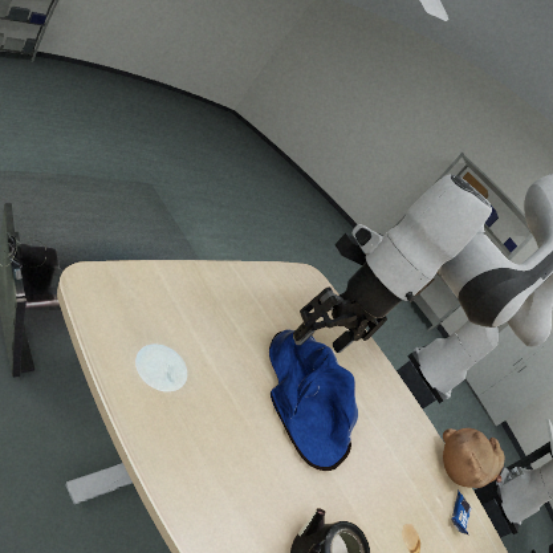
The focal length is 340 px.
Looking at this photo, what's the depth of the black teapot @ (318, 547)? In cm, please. roughly 30.6 cm
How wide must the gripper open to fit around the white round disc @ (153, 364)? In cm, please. roughly 7.3 cm
